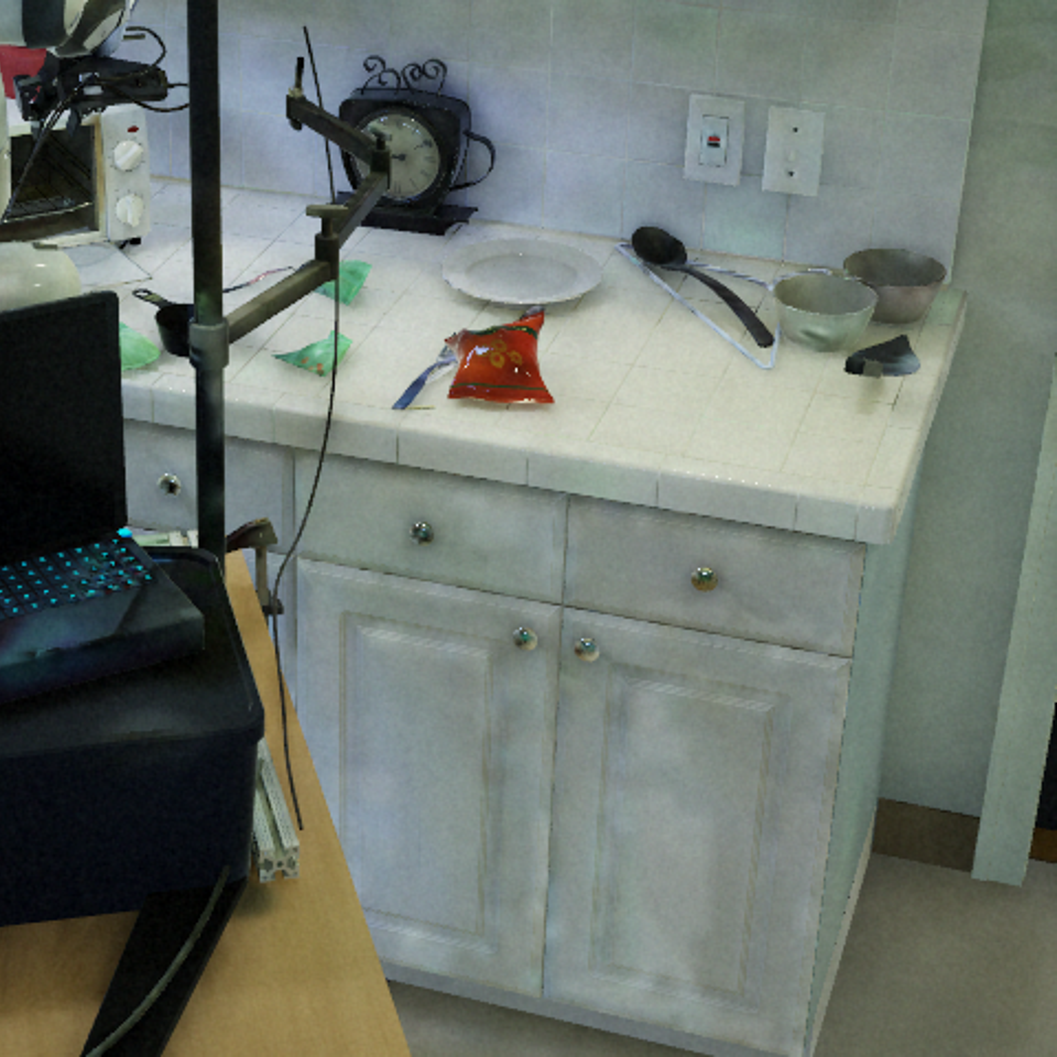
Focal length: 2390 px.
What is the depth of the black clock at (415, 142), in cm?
331.7
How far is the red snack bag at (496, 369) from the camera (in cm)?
288.7
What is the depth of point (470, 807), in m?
3.028
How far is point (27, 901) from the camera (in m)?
2.164
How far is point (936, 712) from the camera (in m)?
3.448
